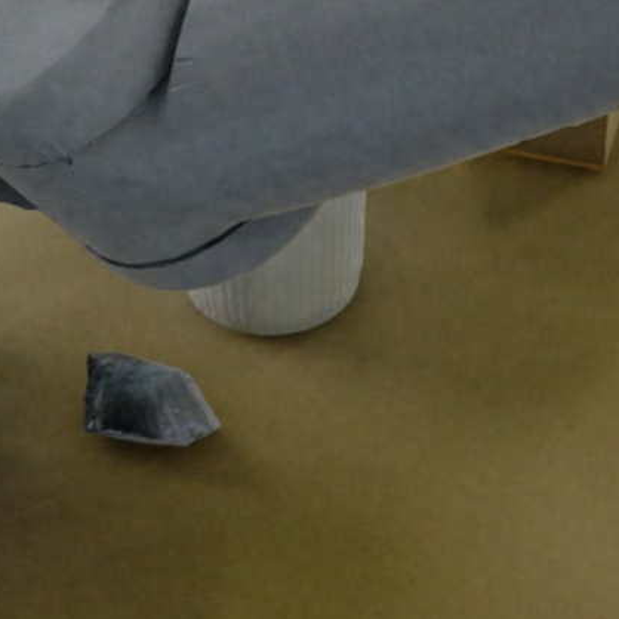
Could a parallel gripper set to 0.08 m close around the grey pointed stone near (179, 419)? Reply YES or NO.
YES

